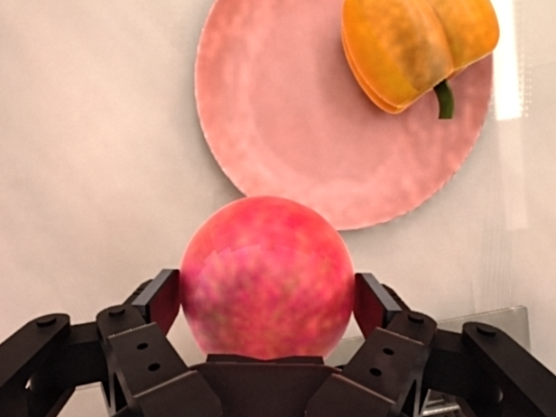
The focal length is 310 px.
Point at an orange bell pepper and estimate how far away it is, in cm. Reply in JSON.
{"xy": [420, 33], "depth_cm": 15.5}
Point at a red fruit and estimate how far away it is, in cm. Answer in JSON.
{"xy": [296, 288], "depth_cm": 11.6}
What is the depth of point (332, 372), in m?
0.075
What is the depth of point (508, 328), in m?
0.260
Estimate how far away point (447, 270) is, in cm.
25.5
